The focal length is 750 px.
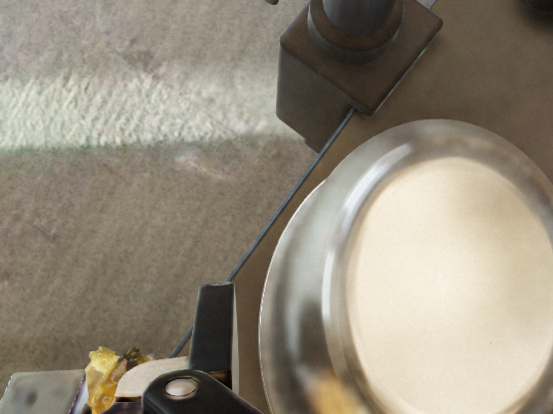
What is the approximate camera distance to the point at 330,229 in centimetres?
14.6

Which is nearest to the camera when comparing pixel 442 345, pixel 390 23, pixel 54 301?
pixel 442 345

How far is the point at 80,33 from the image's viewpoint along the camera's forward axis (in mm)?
1028

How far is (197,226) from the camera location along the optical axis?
0.981 metres

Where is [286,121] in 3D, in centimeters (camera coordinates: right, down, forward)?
(0.4, -3.0, 26.8)

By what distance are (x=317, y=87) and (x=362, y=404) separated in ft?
0.345

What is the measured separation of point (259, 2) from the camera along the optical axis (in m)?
1.041

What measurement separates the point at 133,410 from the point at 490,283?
7.0cm

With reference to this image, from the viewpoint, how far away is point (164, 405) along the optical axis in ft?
0.354

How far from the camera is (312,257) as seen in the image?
14.8 cm

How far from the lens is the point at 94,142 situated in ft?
3.280

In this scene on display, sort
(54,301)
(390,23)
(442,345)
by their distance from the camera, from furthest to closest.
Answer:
(54,301)
(390,23)
(442,345)

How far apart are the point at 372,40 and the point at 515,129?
0.050 meters

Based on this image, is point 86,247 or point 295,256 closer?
point 295,256

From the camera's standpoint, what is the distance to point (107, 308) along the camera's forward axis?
0.959 metres

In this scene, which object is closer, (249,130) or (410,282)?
(410,282)

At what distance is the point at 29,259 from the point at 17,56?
27.9 cm

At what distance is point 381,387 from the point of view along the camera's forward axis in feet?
0.452

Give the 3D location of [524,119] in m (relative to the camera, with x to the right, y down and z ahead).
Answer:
(0.070, -0.025, 0.211)

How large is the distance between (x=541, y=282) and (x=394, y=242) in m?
0.029

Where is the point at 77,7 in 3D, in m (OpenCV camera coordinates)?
(-0.274, -0.274, 1.035)
